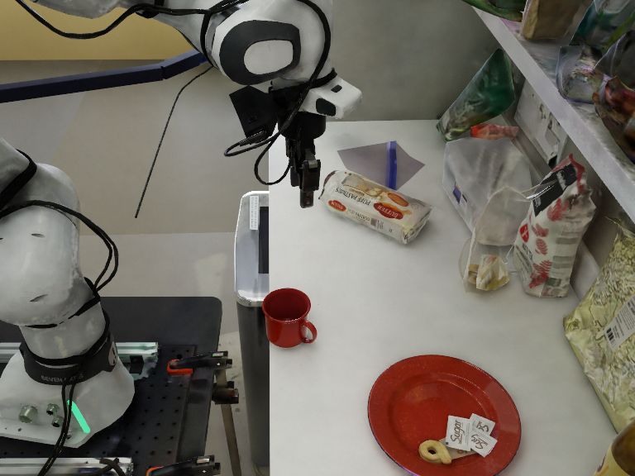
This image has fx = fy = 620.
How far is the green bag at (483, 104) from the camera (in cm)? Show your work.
Physical size: about 12.1 cm
Opposite edges: (464, 89), (498, 115)
Apparent size = sqrt((498 - 464)^2 + (115 - 89)^2) = 43 px
Distance = focal length * physical size / apparent size = 620 * 12.1 / 43 = 174.5 cm
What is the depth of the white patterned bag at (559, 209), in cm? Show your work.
Physical size: about 29.6 cm
Opposite edges: (531, 295), (576, 162)
Apparent size = sqrt((576 - 531)^2 + (295 - 162)^2) = 140 px
Distance = focal length * physical size / apparent size = 620 * 29.6 / 140 = 131.1 cm
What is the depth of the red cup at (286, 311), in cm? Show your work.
Physical size: about 11.4 cm
Opposite edges: (282, 288), (294, 346)
Apparent size = sqrt((294 - 282)^2 + (346 - 288)^2) = 59 px
Distance = focal length * physical size / apparent size = 620 * 11.4 / 59 = 119.8 cm
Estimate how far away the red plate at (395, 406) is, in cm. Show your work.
Physical size: about 25.9 cm
Opposite edges: (367, 415), (519, 415)
Apparent size = 519 - 367 = 152 px
Distance = focal length * physical size / apparent size = 620 * 25.9 / 152 = 105.6 cm
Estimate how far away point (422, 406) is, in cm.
108.6
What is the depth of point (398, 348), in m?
1.191
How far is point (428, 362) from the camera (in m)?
1.142
